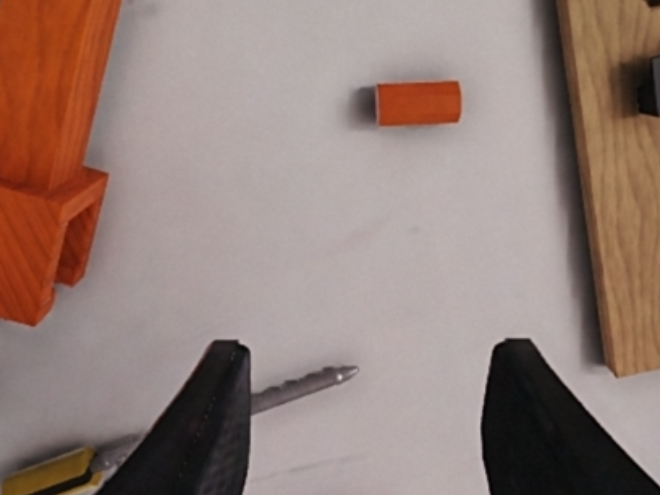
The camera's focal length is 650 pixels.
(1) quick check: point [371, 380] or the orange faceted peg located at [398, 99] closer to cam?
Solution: The orange faceted peg located at [398, 99].
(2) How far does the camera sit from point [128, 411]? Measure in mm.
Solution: 213 millimeters.
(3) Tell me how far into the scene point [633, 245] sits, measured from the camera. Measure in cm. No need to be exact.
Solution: 19 centimeters.
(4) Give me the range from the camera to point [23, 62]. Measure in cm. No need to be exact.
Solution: 15 centimeters.
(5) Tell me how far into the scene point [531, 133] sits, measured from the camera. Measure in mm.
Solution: 186 millimeters.
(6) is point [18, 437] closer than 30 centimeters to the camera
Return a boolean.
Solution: True
